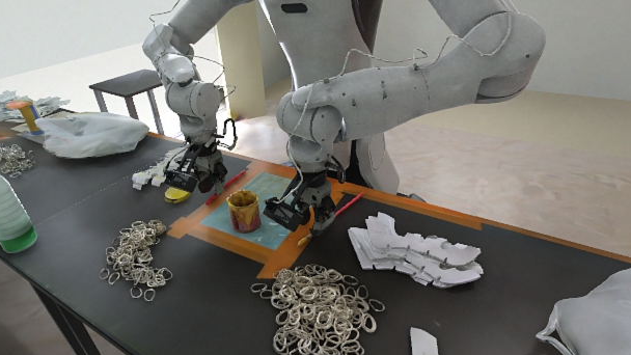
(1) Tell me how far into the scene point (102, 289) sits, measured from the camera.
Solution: approximately 65.3 cm
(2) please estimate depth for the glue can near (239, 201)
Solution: approximately 80.7 cm
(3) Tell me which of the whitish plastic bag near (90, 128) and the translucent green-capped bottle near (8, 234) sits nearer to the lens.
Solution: the translucent green-capped bottle
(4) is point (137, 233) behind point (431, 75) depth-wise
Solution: yes
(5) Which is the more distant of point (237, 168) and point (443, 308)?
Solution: point (237, 168)
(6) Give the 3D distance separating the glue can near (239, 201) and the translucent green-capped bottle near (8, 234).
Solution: approximately 48.4 cm
